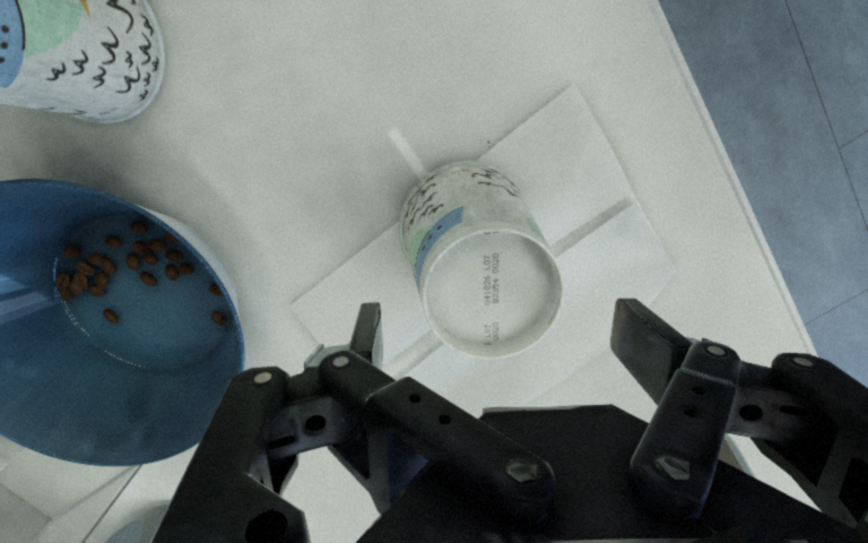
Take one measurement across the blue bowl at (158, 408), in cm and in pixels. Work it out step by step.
Actual size ≈ 16.4 cm
Edge pixels: (122, 199), (122, 465)
Size in pixels = 465 − 199 = 266 px
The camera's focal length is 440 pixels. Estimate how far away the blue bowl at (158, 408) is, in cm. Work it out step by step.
Distance = focal length × actual size ÷ size in pixels = 440 × 16.4 ÷ 266 = 27.1 cm
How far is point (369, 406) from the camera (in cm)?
9.4
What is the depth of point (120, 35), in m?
0.220
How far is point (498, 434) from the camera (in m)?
0.080
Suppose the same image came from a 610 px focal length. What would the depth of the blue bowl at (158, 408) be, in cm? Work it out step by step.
Distance = focal length × actual size ÷ size in pixels = 610 × 16.4 ÷ 266 = 37.6 cm
